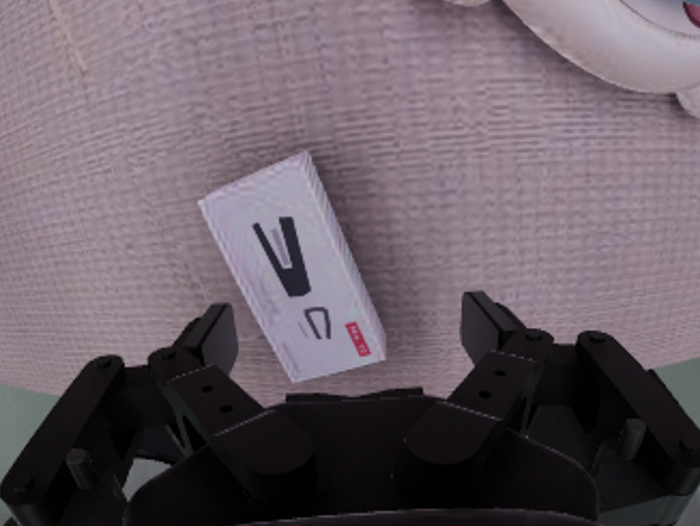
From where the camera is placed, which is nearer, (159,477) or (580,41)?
(159,477)

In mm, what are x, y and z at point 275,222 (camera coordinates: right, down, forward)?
(-38, -21, 208)

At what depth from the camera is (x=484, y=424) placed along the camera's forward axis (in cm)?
6.2

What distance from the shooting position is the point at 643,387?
0.074m

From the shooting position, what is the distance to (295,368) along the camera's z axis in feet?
0.803

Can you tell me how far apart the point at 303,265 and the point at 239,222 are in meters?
0.041

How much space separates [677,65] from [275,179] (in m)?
0.217

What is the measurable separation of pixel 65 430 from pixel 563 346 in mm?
130

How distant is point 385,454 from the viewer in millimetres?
68

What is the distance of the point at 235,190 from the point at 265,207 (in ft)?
0.060

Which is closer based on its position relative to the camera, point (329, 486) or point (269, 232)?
point (329, 486)

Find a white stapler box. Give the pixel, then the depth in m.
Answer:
[318, 333], 0.233 m

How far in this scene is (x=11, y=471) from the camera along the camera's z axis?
5.2cm

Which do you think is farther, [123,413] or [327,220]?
[327,220]

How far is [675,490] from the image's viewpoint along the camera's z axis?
0.050 m

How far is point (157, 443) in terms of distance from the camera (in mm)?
358

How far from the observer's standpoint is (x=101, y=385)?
86 millimetres

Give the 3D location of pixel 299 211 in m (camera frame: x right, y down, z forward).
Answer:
(-0.026, -0.026, 0.205)
